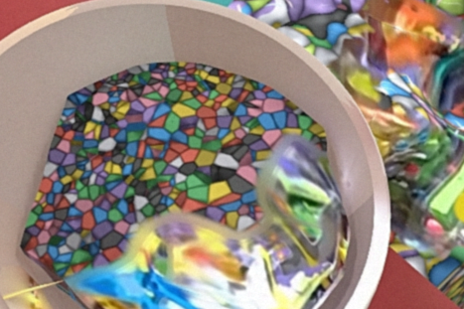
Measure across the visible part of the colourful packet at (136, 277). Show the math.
True span ≈ 7.8 cm
Edge pixels: (102, 243), (163, 305)
Apparent span = sqrt((163 - 102)^2 + (305 - 243)^2) = 87 px
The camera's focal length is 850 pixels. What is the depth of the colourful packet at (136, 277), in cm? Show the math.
Distance from the camera = focal length * true span / apparent span = 850 * 7.8 / 87 = 76.2 cm
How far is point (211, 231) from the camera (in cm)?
71.5
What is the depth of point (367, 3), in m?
1.173
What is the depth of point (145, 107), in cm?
80.6
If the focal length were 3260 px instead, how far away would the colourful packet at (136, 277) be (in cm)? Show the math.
Distance from the camera = focal length * true span / apparent span = 3260 * 7.8 / 87 = 292.3 cm
